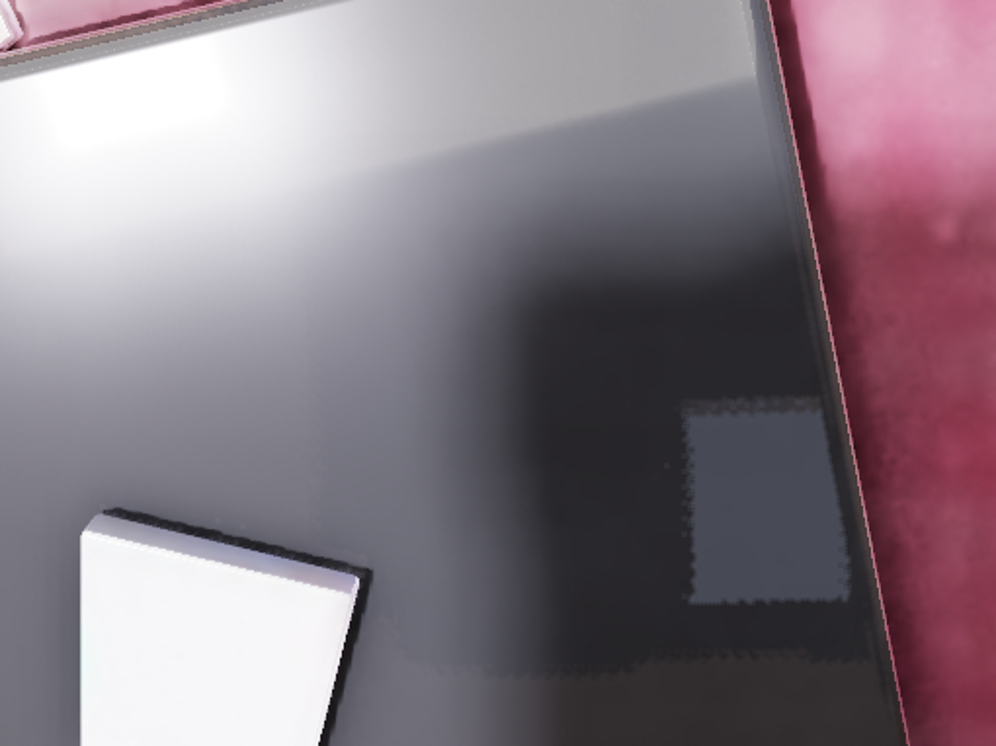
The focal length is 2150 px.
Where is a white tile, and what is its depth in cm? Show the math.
Pixel: (241, 727)
Endpoints: (82, 647), (327, 708)
Size in the image = √((327 - 82)² + (708 - 647)²) = 252 px
Actual size ≈ 1.7 cm
Depth = focal length × actual size / size in the image = 2150 × 1.7 / 252 = 14.5 cm
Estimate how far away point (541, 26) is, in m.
0.139
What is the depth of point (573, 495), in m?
0.150
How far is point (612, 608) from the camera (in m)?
0.153
